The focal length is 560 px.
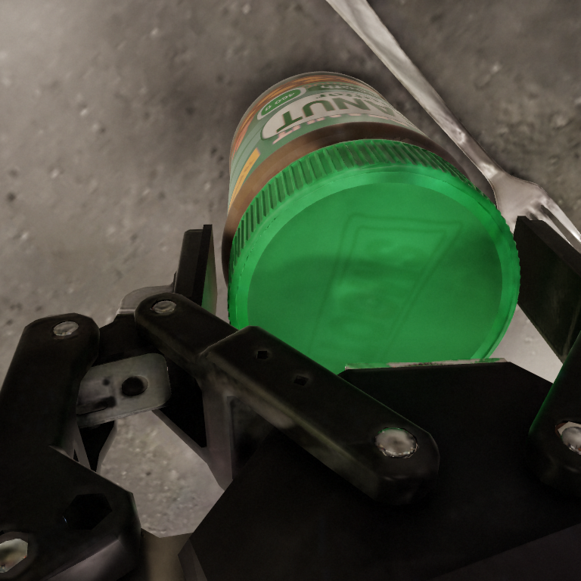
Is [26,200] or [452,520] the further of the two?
[26,200]

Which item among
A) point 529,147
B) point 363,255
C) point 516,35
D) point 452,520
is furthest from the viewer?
point 529,147

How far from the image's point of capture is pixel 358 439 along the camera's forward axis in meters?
0.08

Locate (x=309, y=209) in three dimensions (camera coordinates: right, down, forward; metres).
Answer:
(0.004, -0.018, 0.124)

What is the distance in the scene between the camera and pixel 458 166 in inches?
5.83

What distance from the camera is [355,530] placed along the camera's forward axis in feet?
0.24

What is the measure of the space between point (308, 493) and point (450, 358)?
80 millimetres

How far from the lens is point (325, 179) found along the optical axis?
0.394ft

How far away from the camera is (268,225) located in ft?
0.41

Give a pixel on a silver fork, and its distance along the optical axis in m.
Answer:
(518,194), 0.258 m

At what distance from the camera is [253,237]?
4.93 inches

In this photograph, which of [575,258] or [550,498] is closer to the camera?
[550,498]

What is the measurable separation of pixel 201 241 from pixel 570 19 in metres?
0.19

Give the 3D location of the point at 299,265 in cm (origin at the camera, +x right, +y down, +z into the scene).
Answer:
(0.2, -0.6, 13.1)

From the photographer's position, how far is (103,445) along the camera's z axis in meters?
0.11

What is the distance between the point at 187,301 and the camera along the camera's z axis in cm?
11.4

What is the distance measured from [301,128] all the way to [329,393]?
91mm

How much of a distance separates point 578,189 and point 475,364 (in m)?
0.20
